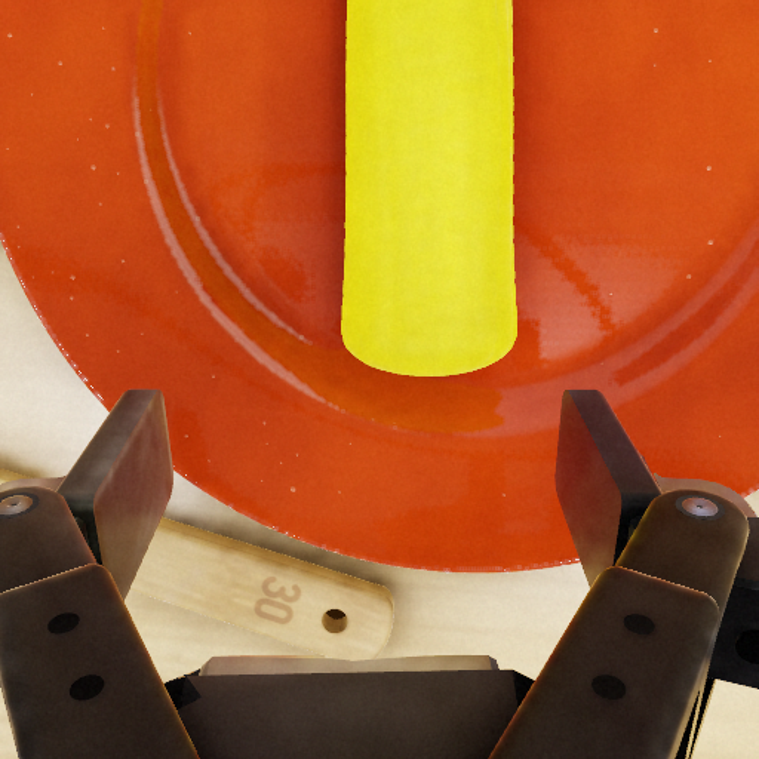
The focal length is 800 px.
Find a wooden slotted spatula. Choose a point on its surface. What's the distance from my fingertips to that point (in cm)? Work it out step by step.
Where the fingertips would meet: at (364, 421), depth ≈ 15.3 cm
Wooden slotted spatula: at (267, 575), depth ≈ 23.4 cm
Forward = object depth − fingertip depth = 23.4 − 15.3 = 8.1 cm
Right of the fingertips ≈ -3.0 cm
Down from the fingertips ≈ 4.9 cm
Total distance = √(forward² + right² + down²) = √(8.1² + (-3.0)² + 4.9²) = 9.9 cm
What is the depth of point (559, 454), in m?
0.145
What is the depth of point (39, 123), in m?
0.203
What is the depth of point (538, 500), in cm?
21.8
